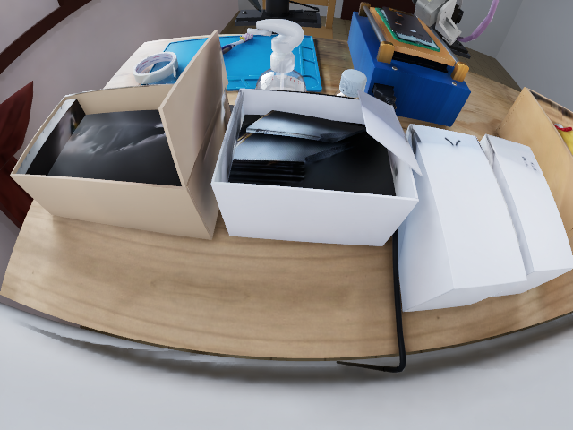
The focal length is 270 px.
estimated depth of pixel [124, 96] ... 293 mm
real distance the brown cardboard box at [98, 201] to the open cardboard box at [259, 219] ... 178 mm
depth to the black power cord at [397, 302] ... 259 mm
depth order pixel [384, 24] vs pixel [344, 224] - farther ... pixel [384, 24]
farther target (the brown cardboard box at [98, 201], pixel [241, 76]) ... pixel [241, 76]
the open cardboard box at [259, 219] camera distance ... 259 mm
